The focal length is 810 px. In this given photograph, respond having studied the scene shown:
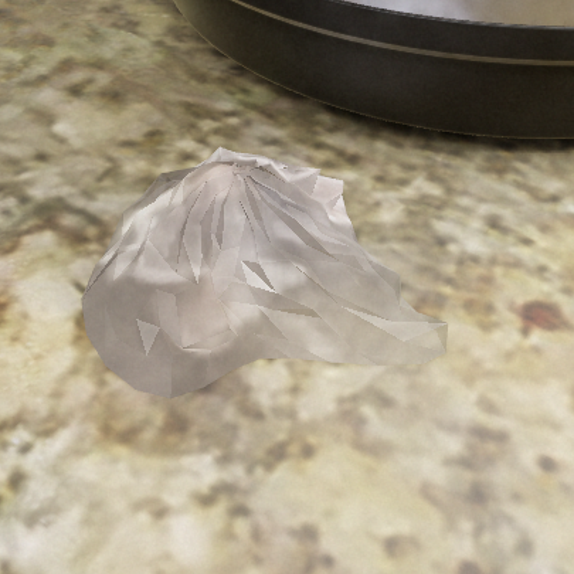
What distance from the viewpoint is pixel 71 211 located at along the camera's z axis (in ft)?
0.639

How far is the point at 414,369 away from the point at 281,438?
0.031 metres

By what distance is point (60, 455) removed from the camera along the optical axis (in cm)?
14.7

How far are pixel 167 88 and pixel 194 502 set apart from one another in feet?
0.439

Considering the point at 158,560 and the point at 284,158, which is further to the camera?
the point at 284,158

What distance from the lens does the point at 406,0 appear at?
0.572 feet

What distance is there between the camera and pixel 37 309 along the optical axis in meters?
0.172

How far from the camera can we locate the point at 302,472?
14.6 centimetres

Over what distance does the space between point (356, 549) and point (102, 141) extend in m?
0.130

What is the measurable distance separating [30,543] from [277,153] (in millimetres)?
117

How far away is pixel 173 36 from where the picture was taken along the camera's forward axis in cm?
25.5

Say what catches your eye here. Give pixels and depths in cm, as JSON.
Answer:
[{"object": "crumpled wrap", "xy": [197, 250], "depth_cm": 15.9}]

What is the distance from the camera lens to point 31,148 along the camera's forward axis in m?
0.212

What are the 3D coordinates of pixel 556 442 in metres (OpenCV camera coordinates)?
(0.050, 0.029, 0.152)

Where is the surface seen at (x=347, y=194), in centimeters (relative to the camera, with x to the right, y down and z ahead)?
(1.5, -2.3, 20.1)

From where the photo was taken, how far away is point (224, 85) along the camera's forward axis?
9.25 inches

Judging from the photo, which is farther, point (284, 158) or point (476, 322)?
point (284, 158)

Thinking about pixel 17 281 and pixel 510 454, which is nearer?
pixel 510 454
